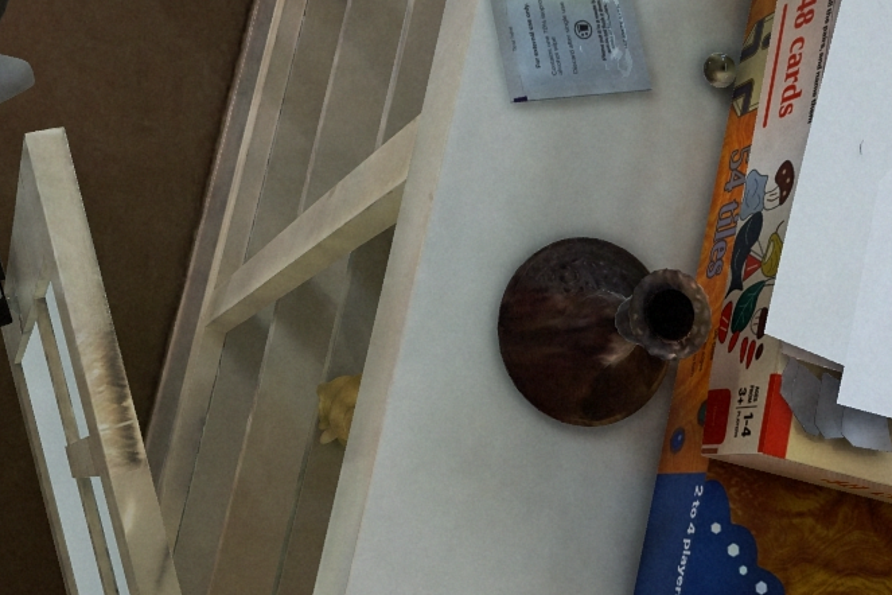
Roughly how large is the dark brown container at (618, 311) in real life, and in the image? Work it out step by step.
True size: about 9.4 cm
Edges: (528, 257), (659, 387)
Size in the image = sqrt((659 - 528)^2 + (387 - 257)^2) = 185 px
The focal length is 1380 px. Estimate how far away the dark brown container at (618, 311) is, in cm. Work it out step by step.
Depth = focal length * true size / size in the image = 1380 * 9.4 / 185 = 70.1 cm
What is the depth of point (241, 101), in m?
1.755
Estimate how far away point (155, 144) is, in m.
1.725
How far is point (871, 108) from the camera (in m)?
0.614
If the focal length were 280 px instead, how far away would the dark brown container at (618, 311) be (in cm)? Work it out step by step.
Depth = focal length * true size / size in the image = 280 * 9.4 / 185 = 14.2 cm
